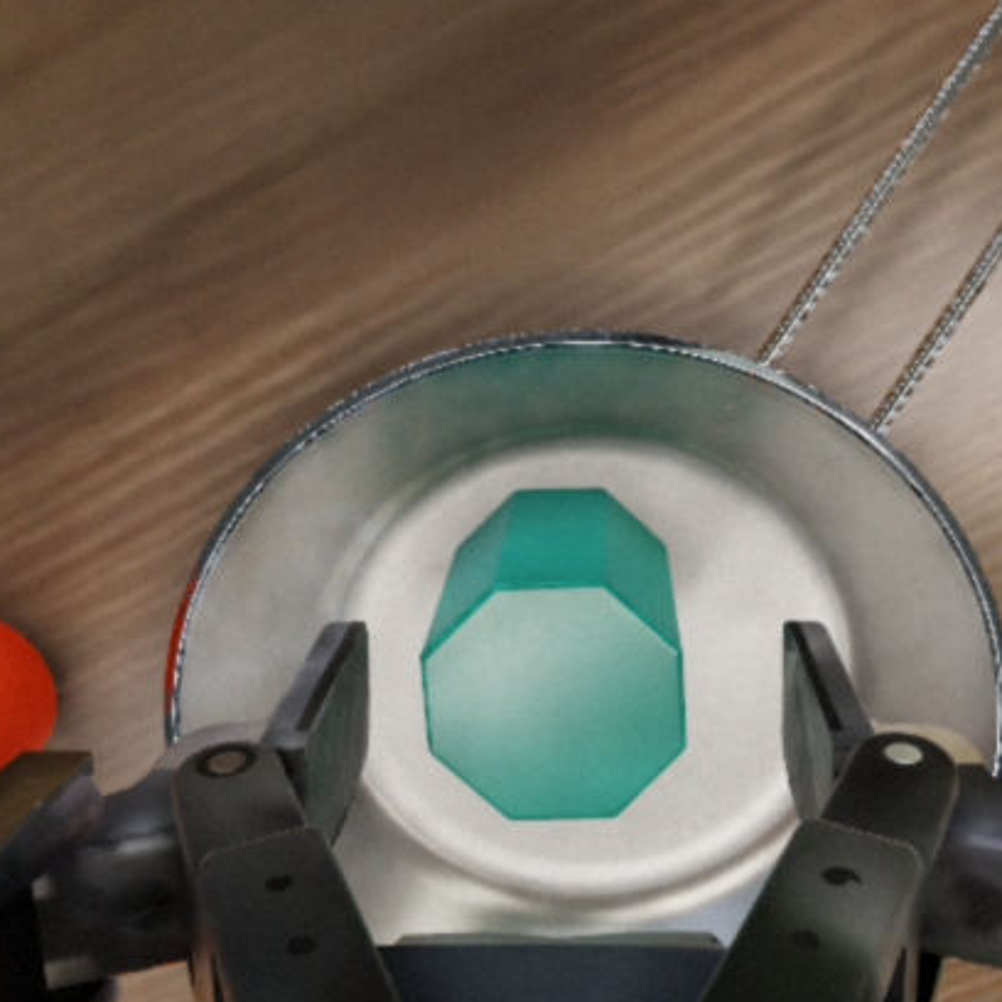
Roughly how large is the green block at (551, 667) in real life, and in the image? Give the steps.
Physical size: about 5.2 cm
Endpoints: (544, 488), (558, 820)
Apparent size = sqrt((558 - 544)^2 + (820 - 488)^2) = 332 px
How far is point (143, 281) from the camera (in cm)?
18.4
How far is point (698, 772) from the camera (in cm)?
20.4
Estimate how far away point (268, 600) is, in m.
0.182
